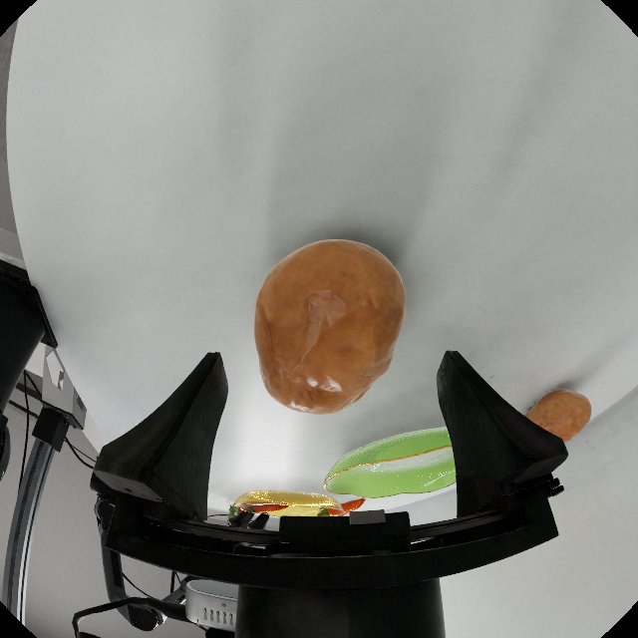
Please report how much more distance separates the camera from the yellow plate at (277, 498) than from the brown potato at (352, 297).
37.9 cm

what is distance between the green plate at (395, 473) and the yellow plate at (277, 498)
22.9 cm

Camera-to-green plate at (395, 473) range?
40.6 cm

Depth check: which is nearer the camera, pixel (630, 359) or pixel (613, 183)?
pixel (613, 183)

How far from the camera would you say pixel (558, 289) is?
14.9 cm

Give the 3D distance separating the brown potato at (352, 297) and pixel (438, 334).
10.8 cm

